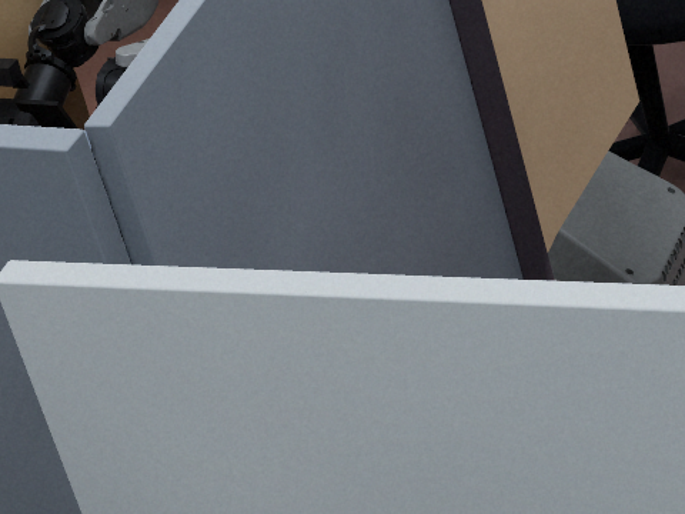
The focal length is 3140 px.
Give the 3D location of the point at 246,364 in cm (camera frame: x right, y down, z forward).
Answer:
(-7.4, 8.3, 241.3)

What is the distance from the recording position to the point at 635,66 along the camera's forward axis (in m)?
4.73

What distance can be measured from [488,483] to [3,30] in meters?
1.51

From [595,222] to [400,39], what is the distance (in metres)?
1.06

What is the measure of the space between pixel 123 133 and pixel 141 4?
1.15 meters

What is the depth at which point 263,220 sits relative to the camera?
2.87 metres

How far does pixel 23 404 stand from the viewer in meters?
2.83

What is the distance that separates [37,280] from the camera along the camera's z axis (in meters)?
2.45

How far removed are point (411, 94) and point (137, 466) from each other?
2.400 ft

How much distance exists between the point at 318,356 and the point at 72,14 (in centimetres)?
138.3

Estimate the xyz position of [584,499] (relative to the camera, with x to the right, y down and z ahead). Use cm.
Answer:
(18.2, 18.2, 236.1)

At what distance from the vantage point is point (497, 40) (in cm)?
340.0

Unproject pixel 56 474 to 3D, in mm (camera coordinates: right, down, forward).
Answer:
(-262, 199, 2875)

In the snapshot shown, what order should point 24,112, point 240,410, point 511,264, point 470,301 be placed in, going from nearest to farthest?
1. point 470,301
2. point 240,410
3. point 511,264
4. point 24,112

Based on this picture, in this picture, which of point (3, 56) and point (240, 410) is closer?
point (240, 410)

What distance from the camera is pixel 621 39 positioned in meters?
3.70

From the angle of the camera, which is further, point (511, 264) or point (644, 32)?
point (644, 32)

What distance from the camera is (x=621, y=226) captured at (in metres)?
4.14

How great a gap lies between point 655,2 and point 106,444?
208.9 centimetres

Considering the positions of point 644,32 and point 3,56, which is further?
point 644,32

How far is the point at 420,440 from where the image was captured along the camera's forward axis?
7.841ft

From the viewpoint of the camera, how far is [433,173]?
3194 mm

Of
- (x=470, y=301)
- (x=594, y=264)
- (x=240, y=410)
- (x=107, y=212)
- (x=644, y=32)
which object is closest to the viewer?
(x=470, y=301)
